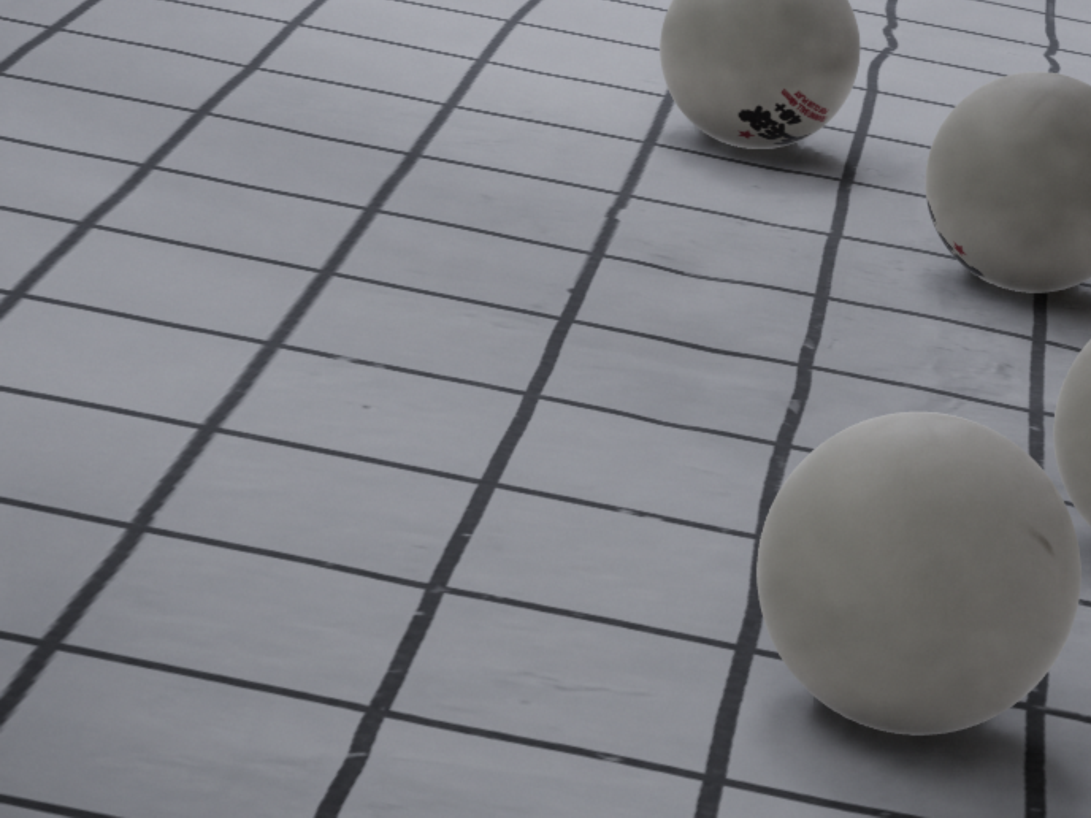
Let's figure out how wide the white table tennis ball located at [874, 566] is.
0.039 metres
